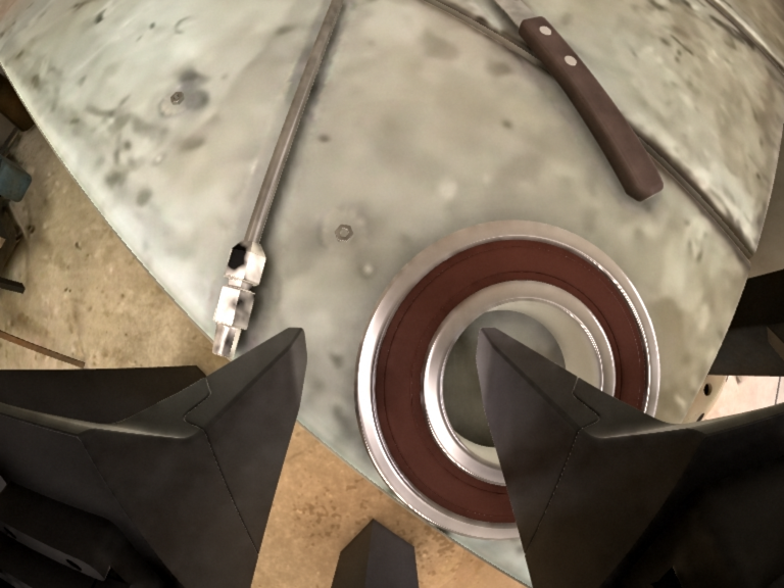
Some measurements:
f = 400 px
**Side of the long thin metal rod at <248, 268> with respect to the end effector: left or right?**
left

**how far is the small knife at <543, 35> in front of gripper along the direction its pointing
Use cm. Number only.**
9.2

**How far from the tips of my gripper is the spot at pixel <192, 231>, in cm? Number only.**
9.8

**Give the horizontal offset in the image from the fingertips to the silver ball bearing at <597, 319>. Use cm. Number only. Count right as positive.**
6.5

**Is the spot at pixel <454, 390> to your left, gripper-wise?**
No

**Looking at the image, is the small knife at <543, 35> situated on the gripper's left or right?**
right

**Is the spot at pixel <613, 116> on the left or right of the gripper as seen in the photo?**
right

**up or down in the cam view to aim at the small knife at <543, 35>**
up

